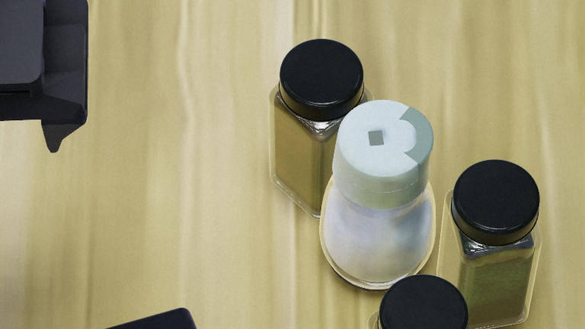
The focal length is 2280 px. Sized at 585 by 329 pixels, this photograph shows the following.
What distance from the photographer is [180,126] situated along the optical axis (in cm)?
126.0

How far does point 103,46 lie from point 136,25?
2.3cm

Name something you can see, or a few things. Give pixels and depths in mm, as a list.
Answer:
- white bottle (349, 236): 1160 mm

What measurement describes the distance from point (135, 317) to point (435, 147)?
0.192m

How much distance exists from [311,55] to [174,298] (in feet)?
0.503

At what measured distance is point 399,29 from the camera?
1.293 meters

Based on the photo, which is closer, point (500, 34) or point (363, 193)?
point (363, 193)

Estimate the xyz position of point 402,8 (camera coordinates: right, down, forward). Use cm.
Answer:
(6.3, -8.9, 130.0)

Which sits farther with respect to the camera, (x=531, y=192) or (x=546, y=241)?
(x=546, y=241)

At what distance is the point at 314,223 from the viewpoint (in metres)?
1.227

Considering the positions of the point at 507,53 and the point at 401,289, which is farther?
the point at 507,53

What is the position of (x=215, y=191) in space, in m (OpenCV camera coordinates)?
(-0.042, 0.015, 1.238)

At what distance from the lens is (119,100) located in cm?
126.8

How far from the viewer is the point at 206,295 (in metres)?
1.205

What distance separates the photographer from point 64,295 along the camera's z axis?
1205 mm

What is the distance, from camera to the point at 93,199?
4.052 ft

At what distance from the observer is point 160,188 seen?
4.065 ft

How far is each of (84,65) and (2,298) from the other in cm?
24.0
